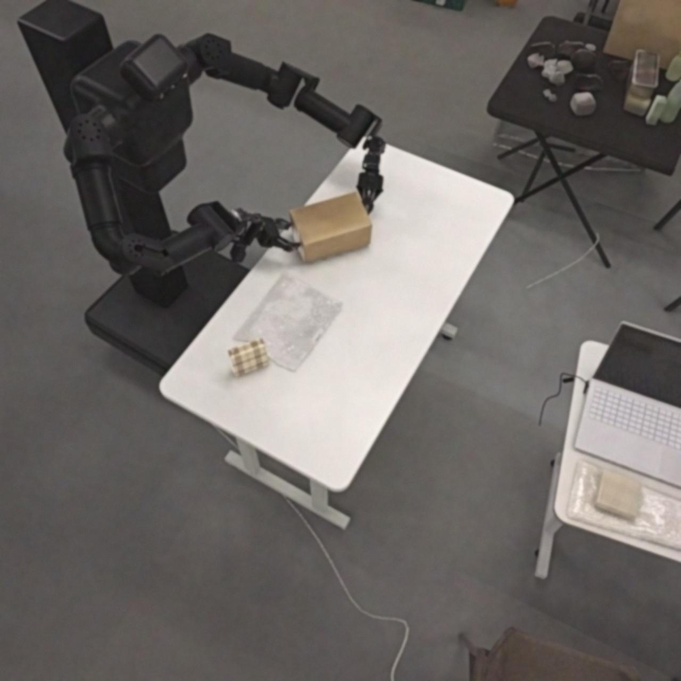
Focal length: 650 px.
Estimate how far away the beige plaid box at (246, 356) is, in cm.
174.5
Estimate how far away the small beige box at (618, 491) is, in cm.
176.2
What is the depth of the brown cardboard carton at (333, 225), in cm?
201.8
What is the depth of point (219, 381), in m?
1.802
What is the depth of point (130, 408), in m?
2.644
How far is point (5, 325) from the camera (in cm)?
286.3
